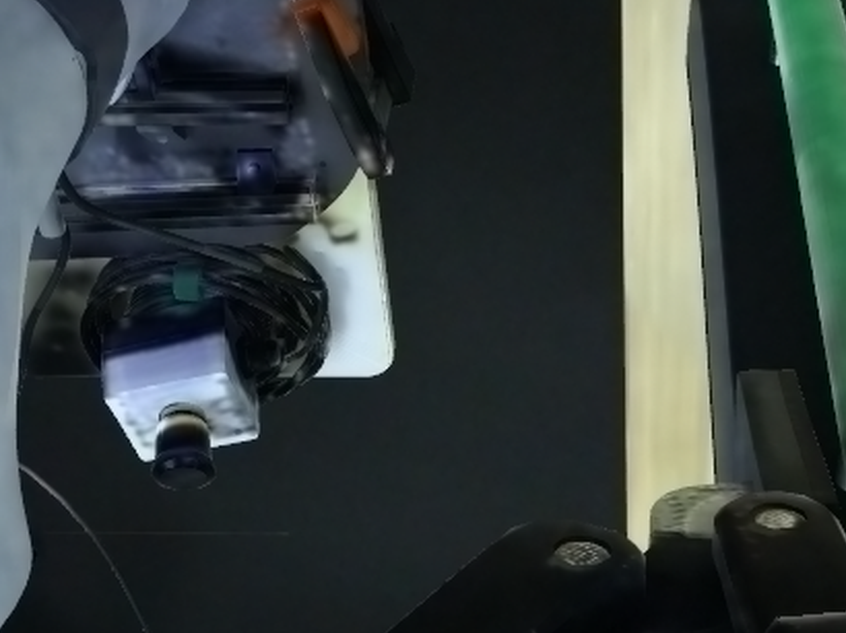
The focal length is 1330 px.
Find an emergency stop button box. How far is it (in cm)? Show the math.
Pixel: (199, 384)
Endpoints: (176, 305), (214, 468)
Size in the image = √((214 - 176)² + (468 - 305)²) = 167 px
Actual size ≈ 10.6 cm
Distance = focal length × actual size / size in the image = 1330 × 10.6 / 167 = 84.4 cm
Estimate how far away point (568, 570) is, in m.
0.115
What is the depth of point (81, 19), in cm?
55.5
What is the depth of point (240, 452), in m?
2.033
